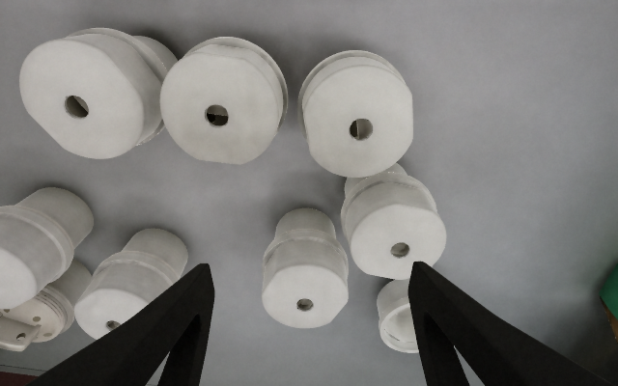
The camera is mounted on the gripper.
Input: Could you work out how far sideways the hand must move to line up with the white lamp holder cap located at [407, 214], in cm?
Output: right 4.4
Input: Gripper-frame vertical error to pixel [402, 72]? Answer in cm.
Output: up 3.8
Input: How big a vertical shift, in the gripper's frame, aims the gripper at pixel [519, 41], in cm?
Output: up 5.4
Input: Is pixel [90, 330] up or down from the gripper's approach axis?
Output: down
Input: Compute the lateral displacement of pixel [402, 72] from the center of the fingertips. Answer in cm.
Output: right 5.0
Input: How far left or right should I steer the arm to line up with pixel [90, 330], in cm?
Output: left 12.0
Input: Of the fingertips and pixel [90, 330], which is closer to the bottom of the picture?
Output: pixel [90, 330]
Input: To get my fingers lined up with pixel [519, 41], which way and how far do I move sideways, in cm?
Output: right 10.9
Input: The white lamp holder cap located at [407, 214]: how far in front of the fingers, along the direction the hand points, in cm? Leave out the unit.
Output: 4.7
